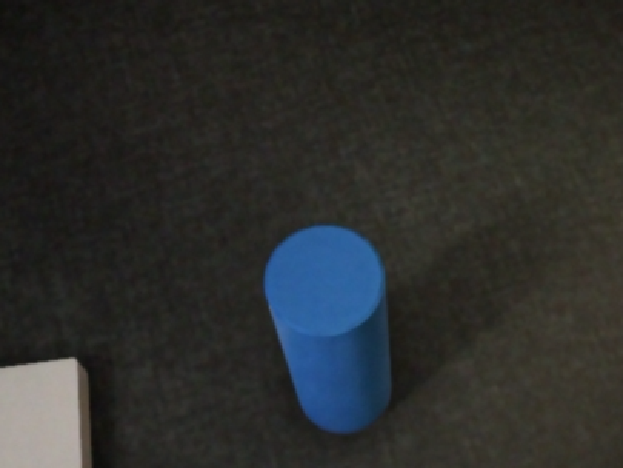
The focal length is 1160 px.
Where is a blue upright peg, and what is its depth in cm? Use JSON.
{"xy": [339, 339], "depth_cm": 15.2}
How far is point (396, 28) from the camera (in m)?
0.227
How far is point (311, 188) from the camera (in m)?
0.213
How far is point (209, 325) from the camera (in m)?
0.202
